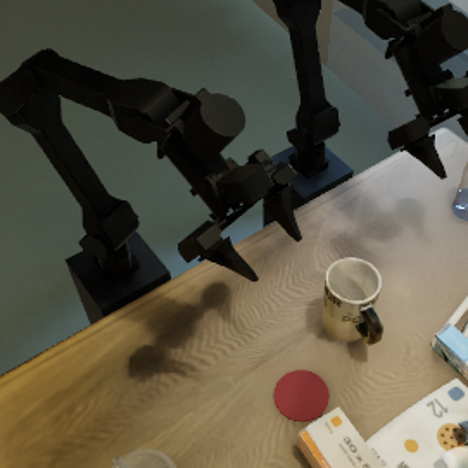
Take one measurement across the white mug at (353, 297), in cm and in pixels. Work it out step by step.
Physical span ~ 14.4 cm
Endpoints: (353, 257), (353, 339)
Span in pixels = 339 - 257 = 82 px
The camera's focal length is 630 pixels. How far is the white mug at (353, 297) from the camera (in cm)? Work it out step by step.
Depth = focal length * physical span / span in pixels = 630 * 14.4 / 82 = 110.6 cm
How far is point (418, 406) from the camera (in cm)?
102.5
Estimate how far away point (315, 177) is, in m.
1.352
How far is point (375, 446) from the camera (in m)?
0.979
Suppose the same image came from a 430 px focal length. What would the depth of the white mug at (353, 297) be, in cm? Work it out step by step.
Depth = focal length * physical span / span in pixels = 430 * 14.4 / 82 = 75.5 cm
